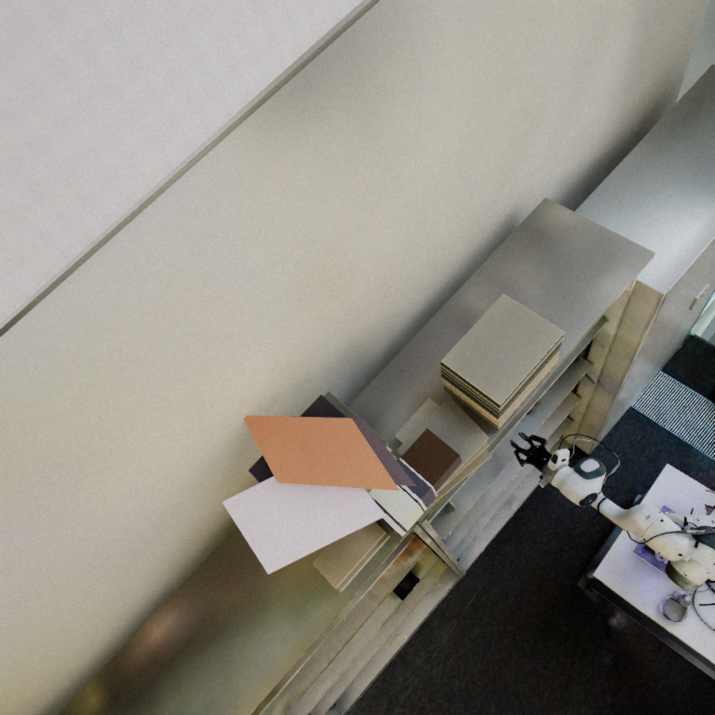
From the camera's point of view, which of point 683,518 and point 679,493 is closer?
point 683,518

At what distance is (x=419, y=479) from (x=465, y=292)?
61.1 cm

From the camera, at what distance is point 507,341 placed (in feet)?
4.46

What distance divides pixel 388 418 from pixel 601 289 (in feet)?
2.30

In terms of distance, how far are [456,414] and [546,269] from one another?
21.03 inches

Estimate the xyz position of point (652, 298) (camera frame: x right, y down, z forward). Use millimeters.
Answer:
(928, -186, 1729)

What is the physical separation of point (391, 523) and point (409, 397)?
380 mm

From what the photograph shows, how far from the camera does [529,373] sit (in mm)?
1319

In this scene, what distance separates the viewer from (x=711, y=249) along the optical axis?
183.8 centimetres

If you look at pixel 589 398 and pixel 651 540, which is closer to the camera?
pixel 651 540

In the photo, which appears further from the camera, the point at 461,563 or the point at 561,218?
the point at 461,563

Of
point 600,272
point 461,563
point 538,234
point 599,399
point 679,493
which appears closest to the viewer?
point 600,272

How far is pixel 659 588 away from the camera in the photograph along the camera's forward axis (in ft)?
7.40

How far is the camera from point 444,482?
136.3cm

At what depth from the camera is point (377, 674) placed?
9.769 ft

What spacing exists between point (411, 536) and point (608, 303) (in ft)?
2.94

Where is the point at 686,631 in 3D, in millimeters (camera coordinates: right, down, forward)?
(1304, 1086, 2175)

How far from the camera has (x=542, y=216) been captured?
169.0 centimetres

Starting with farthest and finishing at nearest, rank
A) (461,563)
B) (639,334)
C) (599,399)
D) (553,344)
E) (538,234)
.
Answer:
(461,563) > (599,399) > (639,334) > (538,234) > (553,344)

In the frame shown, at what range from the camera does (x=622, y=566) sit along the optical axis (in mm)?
2321

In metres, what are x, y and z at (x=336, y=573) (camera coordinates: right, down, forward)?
(-0.050, 0.513, 1.308)

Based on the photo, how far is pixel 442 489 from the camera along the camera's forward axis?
1398 mm

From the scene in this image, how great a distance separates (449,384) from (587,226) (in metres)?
0.67
